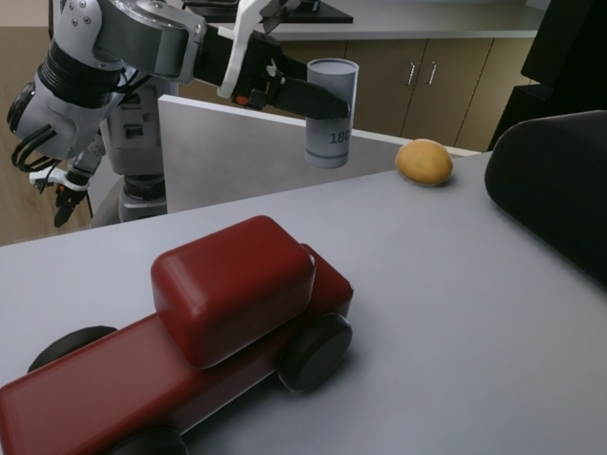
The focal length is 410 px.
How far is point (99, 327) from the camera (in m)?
0.195
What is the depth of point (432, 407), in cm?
22.7
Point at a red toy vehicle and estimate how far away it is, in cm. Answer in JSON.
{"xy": [120, 422], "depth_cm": 15.6}
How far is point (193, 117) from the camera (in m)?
0.551
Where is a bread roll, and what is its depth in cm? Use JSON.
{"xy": [427, 155], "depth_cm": 40.2}
